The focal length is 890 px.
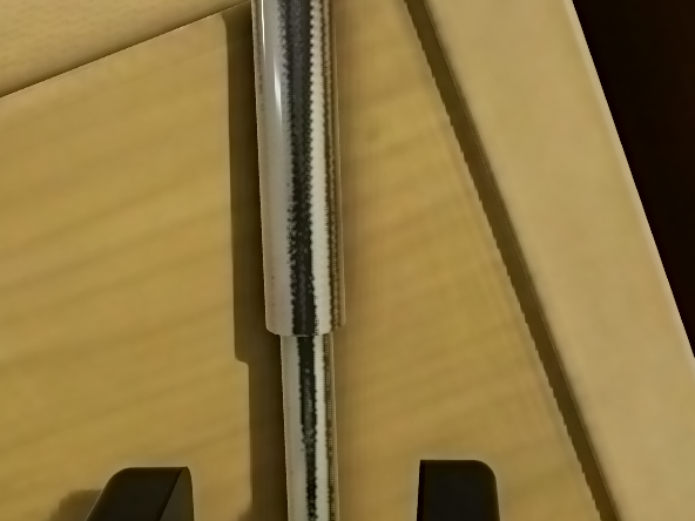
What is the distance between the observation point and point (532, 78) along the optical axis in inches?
4.22

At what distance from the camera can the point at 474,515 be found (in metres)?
0.075

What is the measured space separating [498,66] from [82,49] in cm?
7.7

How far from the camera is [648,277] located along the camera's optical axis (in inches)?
4.50

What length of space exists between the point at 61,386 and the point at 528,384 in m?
0.064

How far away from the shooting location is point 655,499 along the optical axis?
0.407ft

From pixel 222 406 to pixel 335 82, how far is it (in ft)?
0.166

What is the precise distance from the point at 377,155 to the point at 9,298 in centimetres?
5.3

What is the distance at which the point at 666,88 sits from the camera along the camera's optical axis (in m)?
0.469

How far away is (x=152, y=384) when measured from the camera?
0.422ft

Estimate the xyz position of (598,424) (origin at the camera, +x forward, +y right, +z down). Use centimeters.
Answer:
(12.1, 3.4, 2.2)

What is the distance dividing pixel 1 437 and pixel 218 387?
0.103 feet

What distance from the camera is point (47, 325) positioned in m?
0.127

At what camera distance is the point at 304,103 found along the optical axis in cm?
10.1

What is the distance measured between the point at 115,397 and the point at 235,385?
0.017m

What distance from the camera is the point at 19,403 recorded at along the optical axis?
0.430 feet

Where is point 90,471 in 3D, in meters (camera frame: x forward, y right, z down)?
(0.133, -0.035, 0.029)

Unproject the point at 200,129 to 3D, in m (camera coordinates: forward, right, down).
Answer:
(0.117, -0.019, -0.017)
